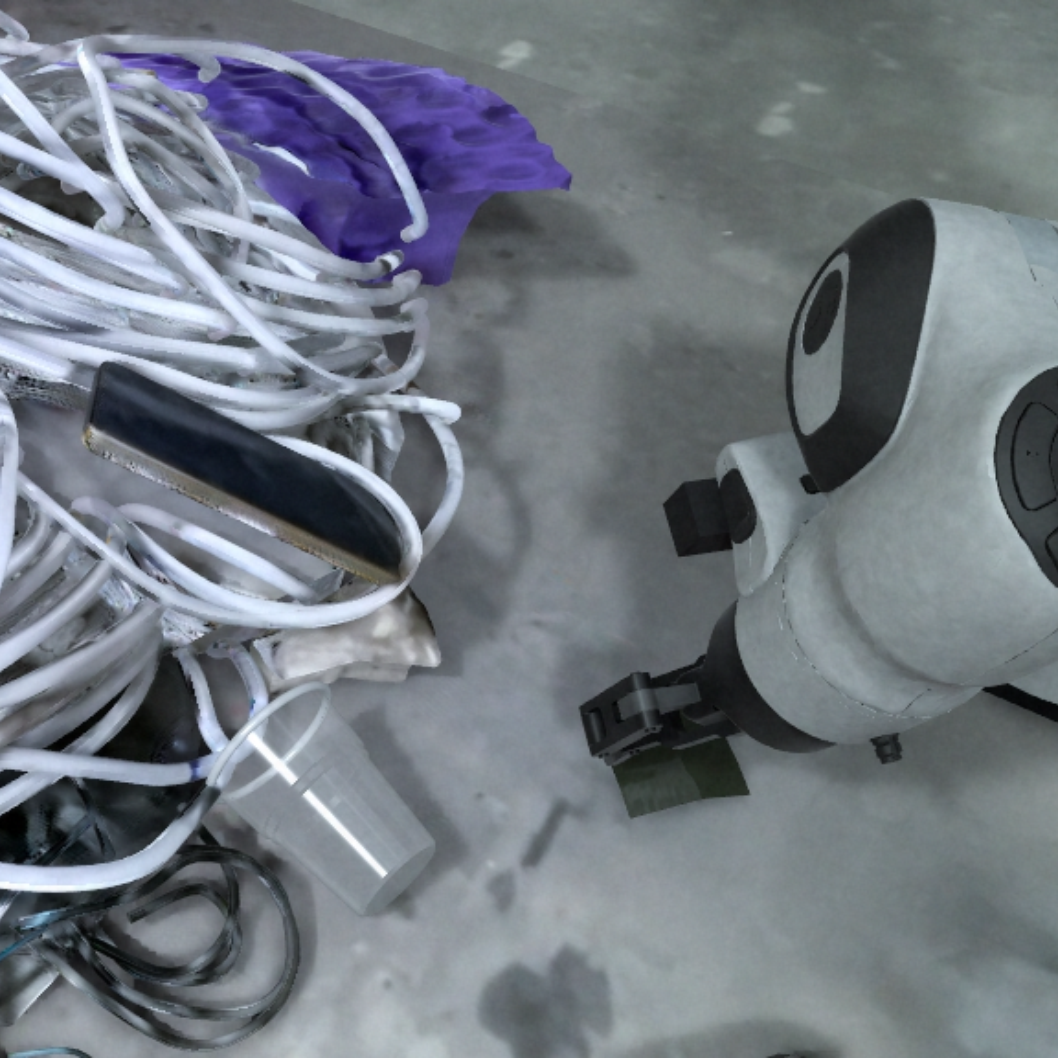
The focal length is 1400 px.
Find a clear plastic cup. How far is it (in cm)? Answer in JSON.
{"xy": [298, 805], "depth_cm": 65.2}
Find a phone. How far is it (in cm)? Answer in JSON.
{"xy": [337, 515], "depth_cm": 68.8}
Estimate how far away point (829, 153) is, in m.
1.240
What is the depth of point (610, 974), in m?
0.660
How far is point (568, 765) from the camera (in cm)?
74.5
